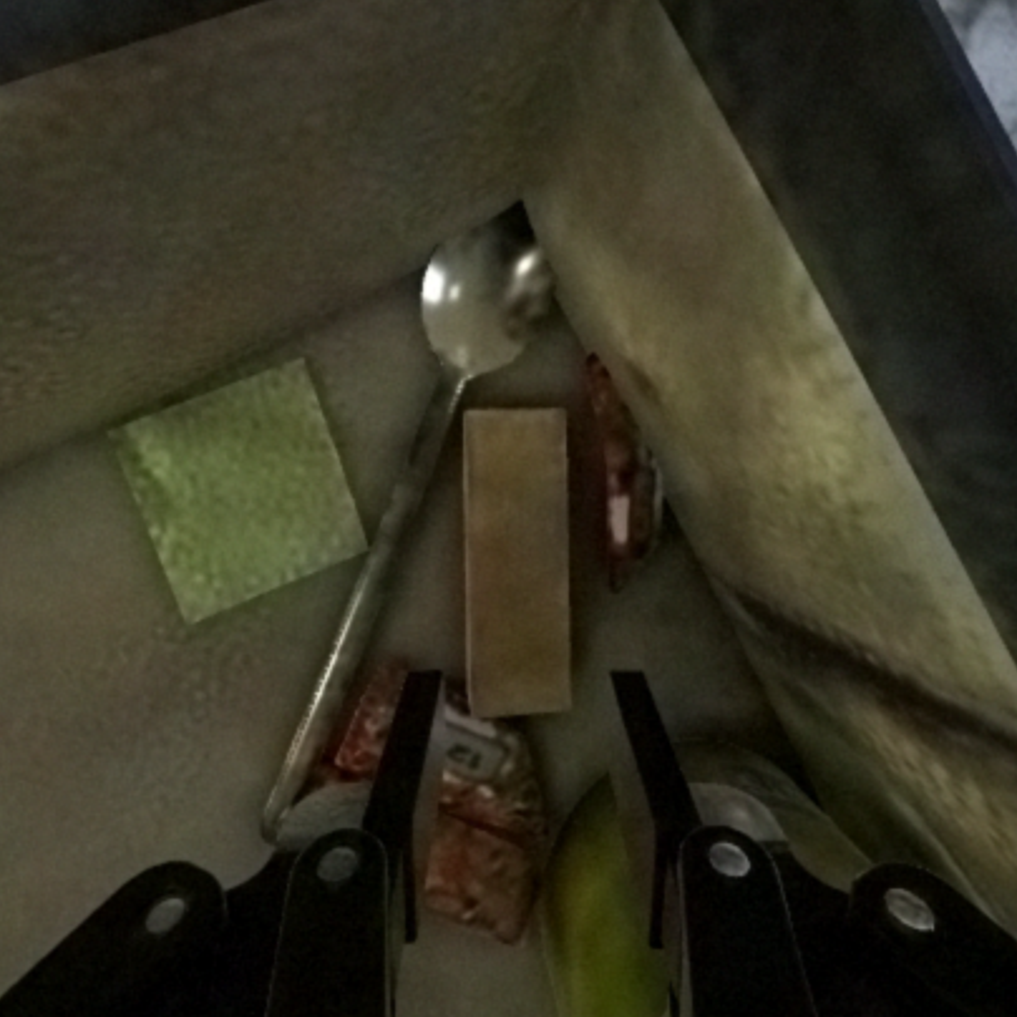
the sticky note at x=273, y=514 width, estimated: 1.9 inches
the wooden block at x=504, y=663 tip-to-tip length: 2.9 inches
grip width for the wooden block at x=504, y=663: 1.0 inches
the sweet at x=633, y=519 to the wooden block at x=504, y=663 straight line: 1.9 inches
